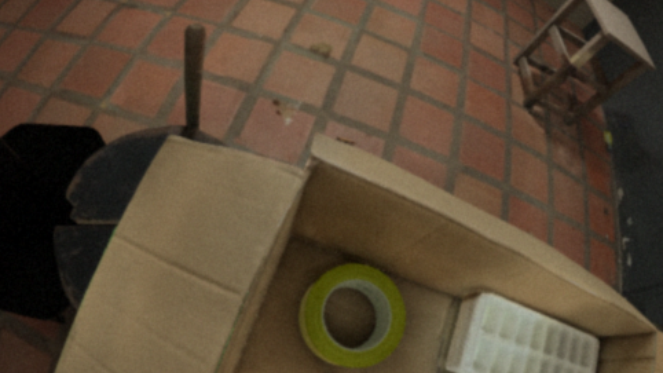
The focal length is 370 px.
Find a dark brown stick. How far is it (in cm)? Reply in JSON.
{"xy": [198, 46], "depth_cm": 27.9}
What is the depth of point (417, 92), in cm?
150.8
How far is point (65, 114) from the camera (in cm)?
102.5
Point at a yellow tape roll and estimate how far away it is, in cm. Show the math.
Position in the image: (315, 299)
Edges: (298, 315), (405, 315)
Size in the image = 405 - 298 = 107 px
Real size ≈ 11.6 cm
Distance from the camera = focal length × real size / size in the image = 370 × 11.6 / 107 = 40.1 cm
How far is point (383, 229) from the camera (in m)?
0.35
